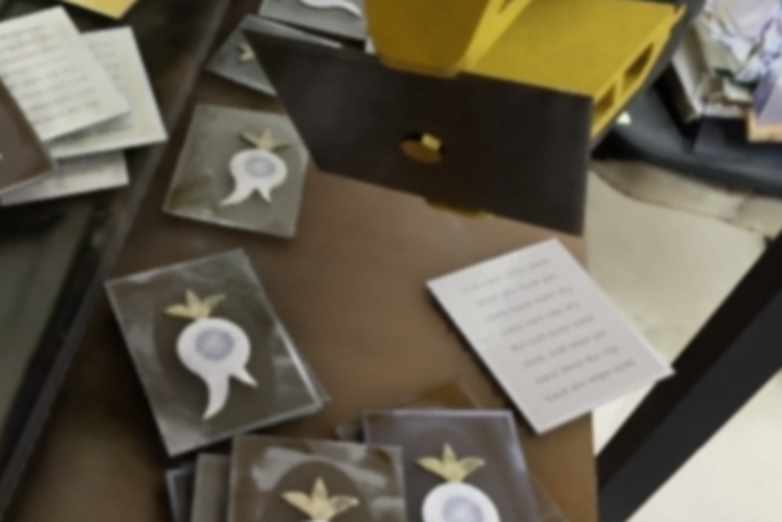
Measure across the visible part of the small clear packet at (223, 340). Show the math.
Real size: about 4.2 cm
Opposite edges: (137, 374), (277, 320)
Size in pixels = sqrt((277 - 137)^2 + (374 - 320)^2) = 150 px
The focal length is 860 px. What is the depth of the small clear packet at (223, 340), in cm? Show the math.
Depth = focal length * real size / size in pixels = 860 * 4.2 / 150 = 24.1 cm
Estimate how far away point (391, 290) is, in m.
0.265
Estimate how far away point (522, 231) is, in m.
0.289
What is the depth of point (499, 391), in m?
0.246
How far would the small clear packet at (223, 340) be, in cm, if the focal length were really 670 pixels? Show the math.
Depth = focal length * real size / size in pixels = 670 * 4.2 / 150 = 18.8 cm
